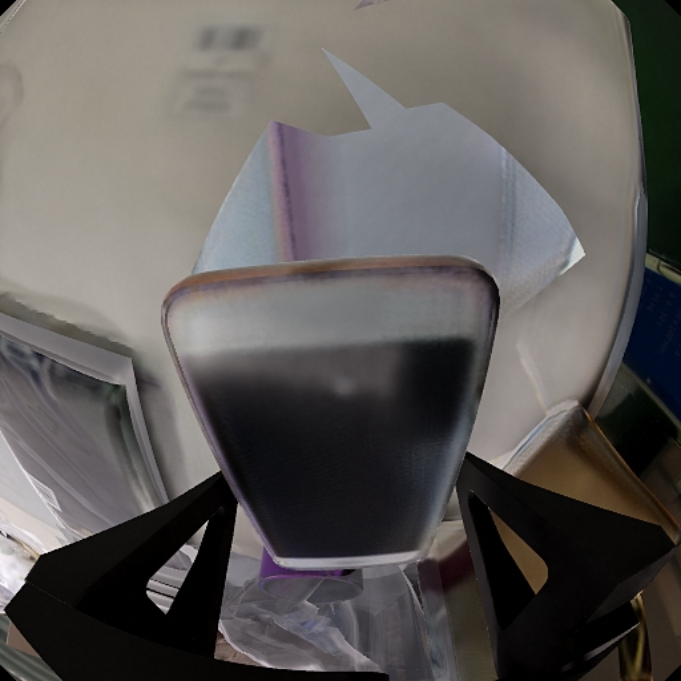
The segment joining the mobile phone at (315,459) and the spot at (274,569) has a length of 169 mm.
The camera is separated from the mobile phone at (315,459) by 93 mm.
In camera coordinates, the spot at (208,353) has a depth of 73 mm.
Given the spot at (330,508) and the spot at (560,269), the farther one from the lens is the spot at (560,269).
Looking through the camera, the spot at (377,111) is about 100 mm away.
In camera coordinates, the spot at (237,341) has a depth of 72 mm.
